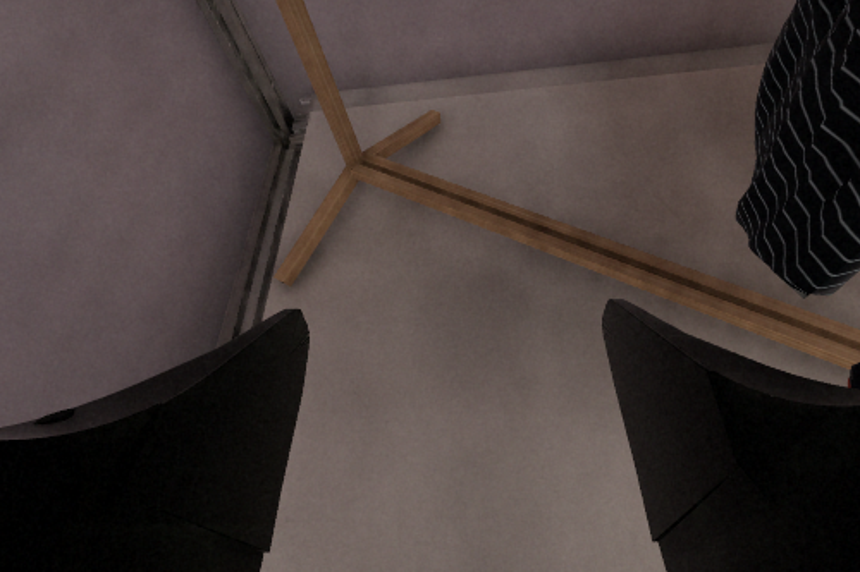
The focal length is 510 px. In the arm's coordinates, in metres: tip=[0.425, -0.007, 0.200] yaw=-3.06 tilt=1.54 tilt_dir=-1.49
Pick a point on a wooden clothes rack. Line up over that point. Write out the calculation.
Wooden clothes rack: pixel (769, 323)
Spot straight below the gripper: (511, 502)
Gap right in the picture ≈ 0.203 m
Gap up in the picture ≈ 0.104 m
Picture right, in the arm's axes = (cos(yaw), sin(yaw)) = (cos(-3.06), sin(-3.06)) = (-0.997, -0.082)
Picture up, in the arm's axes = (-sin(yaw), cos(yaw)) = (0.082, -0.997)
Move = gap right × picture right + gap up × picture up = 0.203 × (-0.997, -0.082) + 0.104 × (0.082, -0.997) = (-0.194, -0.120) m
Goal = tip + move = (0.425, -0.007) + (-0.194, -0.120) = (0.231, -0.127) m
Distance to move = √((-0.194)² + (-0.120)²) = 0.228 m
Lined up before the move (within 0.02 m)? 0.228 ≥ 0.02, so no
